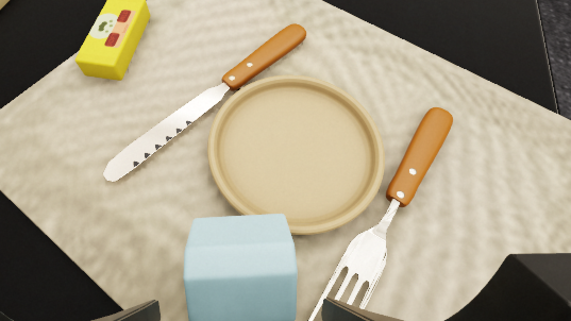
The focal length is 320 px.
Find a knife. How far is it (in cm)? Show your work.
Location: (280, 46)
Edges: (104, 177), (303, 27)
Apparent size = sqrt((303 - 104)**2 + (177 - 27)**2) = 249 px
Real size ~ 20.3 cm
Distance from the camera = focal length * real size / apparent size = 320 * 20.3 / 249 = 26.1 cm
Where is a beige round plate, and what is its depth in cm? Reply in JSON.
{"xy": [308, 122], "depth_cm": 24.5}
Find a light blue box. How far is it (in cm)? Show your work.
Location: (232, 274)
Edges: (184, 274), (296, 268)
Apparent size = sqrt((296 - 184)**2 + (274 - 268)**2) = 112 px
Real size ~ 4.5 cm
Distance from the camera = focal length * real size / apparent size = 320 * 4.5 / 112 = 12.9 cm
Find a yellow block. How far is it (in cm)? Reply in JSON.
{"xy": [129, 15], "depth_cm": 27.5}
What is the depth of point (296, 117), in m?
0.247
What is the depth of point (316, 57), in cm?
28.4
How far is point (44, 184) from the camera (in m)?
0.223
